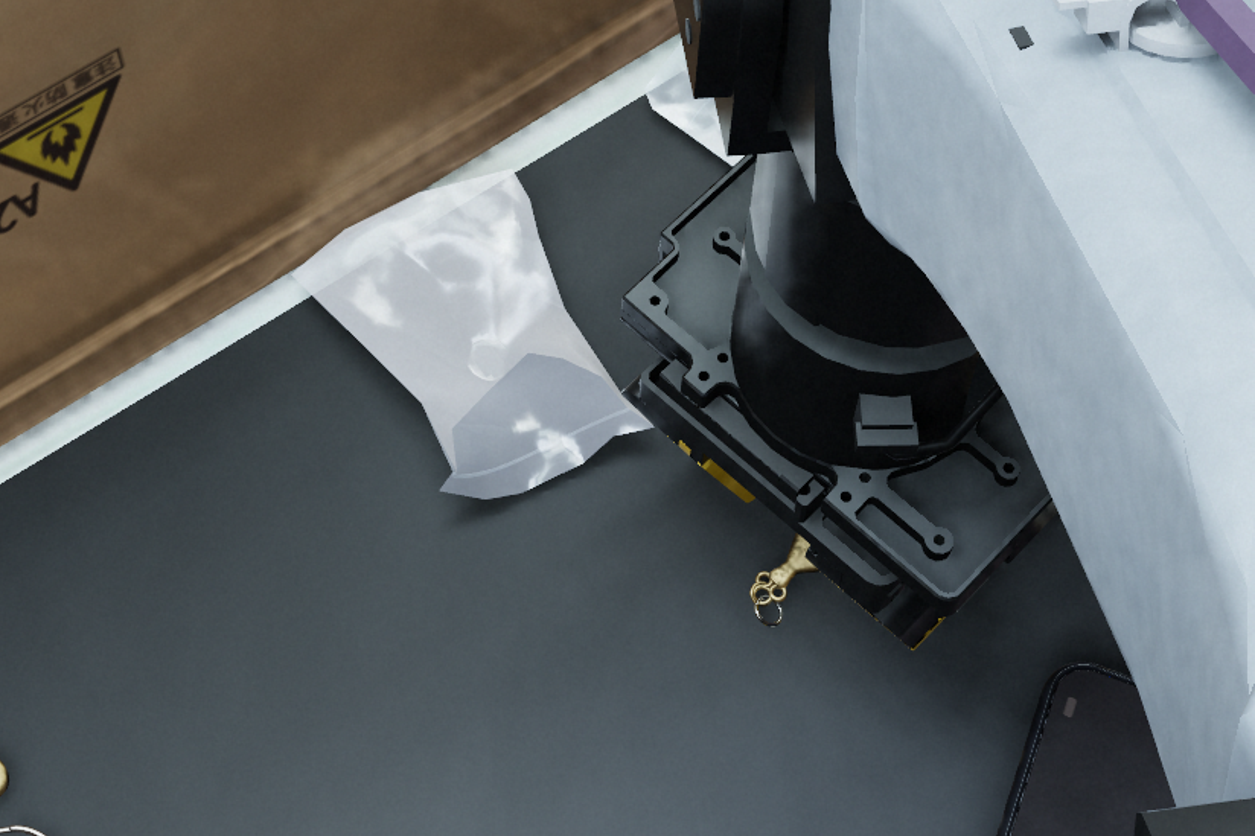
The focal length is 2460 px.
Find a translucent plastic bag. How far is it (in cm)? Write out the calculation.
Location: (549, 402)
Endpoints: (393, 205), (544, 481)
Span in the image = √((544 - 393)² + (481 - 205)²) = 315 px
Real span ≈ 8.7 cm
Distance = focal length · real span / span in the image = 2460 · 8.7 / 315 = 67.9 cm
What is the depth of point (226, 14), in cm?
56.5
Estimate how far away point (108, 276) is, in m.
0.613
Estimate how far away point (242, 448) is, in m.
0.641
